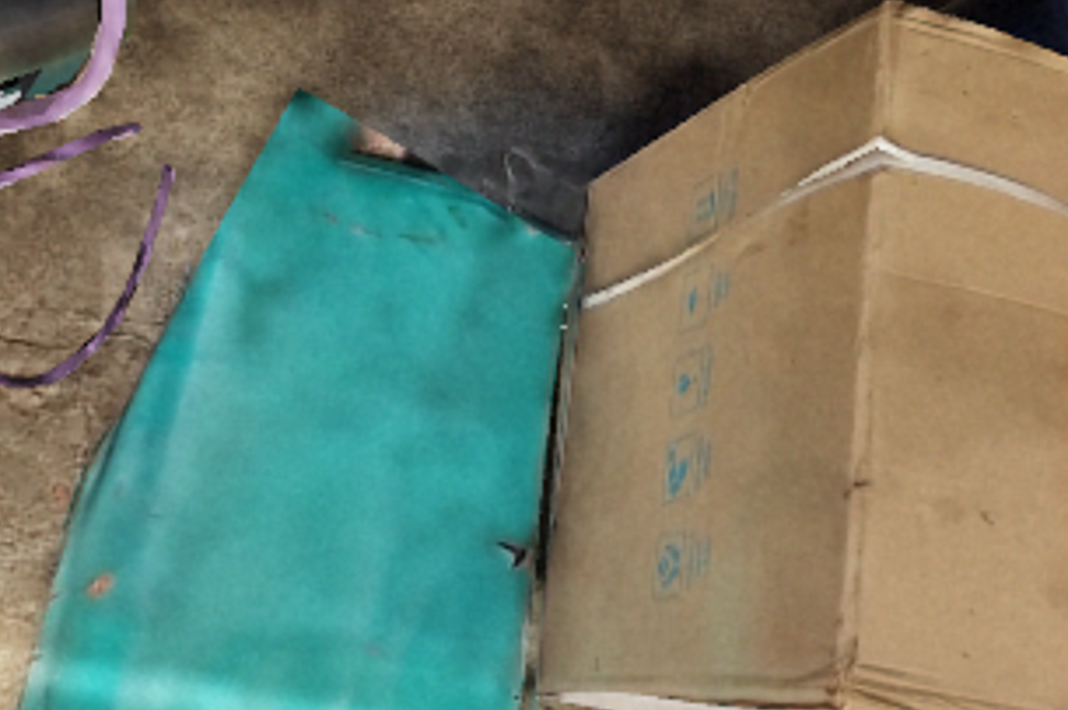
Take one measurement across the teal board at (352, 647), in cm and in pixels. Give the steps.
True size ≈ 45.4 cm
Edges: (49, 588), (524, 681)
Size in pixels = √((524 - 49)² + (681 - 588)²) = 484 px
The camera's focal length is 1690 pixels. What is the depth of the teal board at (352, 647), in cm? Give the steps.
Distance = focal length · true size / size in pixels = 1690 · 45.4 / 484 = 158.5 cm
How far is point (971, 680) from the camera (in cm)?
119.5
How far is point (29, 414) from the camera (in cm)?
158.5
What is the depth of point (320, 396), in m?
1.57
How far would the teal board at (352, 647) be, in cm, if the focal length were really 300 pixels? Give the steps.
Distance = focal length · true size / size in pixels = 300 · 45.4 / 484 = 28.1 cm
